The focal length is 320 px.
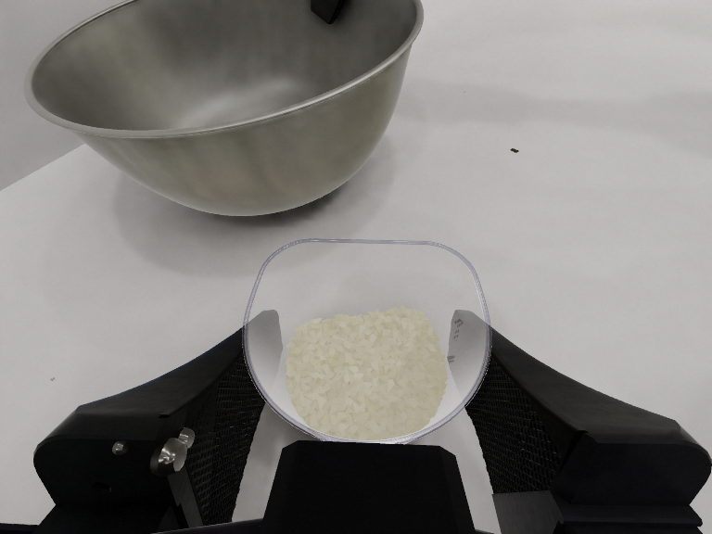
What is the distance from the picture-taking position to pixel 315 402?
115mm

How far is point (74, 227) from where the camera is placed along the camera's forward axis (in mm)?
226

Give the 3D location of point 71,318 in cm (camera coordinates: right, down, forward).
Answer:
(-16.6, 3.0, 18.5)

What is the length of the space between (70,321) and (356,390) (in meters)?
0.178

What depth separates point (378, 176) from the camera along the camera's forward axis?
24.4 cm

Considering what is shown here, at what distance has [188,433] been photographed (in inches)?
2.29

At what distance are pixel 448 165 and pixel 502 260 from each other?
94mm

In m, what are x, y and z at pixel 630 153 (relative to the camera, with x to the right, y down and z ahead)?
(0.216, -0.089, 0.249)

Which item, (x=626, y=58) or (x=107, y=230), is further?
(x=626, y=58)

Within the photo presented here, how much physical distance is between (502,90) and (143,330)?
14.12 inches

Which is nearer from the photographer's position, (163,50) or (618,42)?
(163,50)

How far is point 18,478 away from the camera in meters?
0.140

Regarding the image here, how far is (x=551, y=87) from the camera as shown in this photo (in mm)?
308

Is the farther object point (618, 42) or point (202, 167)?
point (618, 42)

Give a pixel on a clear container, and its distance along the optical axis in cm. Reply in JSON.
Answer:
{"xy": [448, 286], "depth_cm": 11.4}

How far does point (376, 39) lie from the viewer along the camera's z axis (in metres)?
0.233

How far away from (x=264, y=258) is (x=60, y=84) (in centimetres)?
14.9

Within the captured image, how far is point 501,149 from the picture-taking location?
257 millimetres
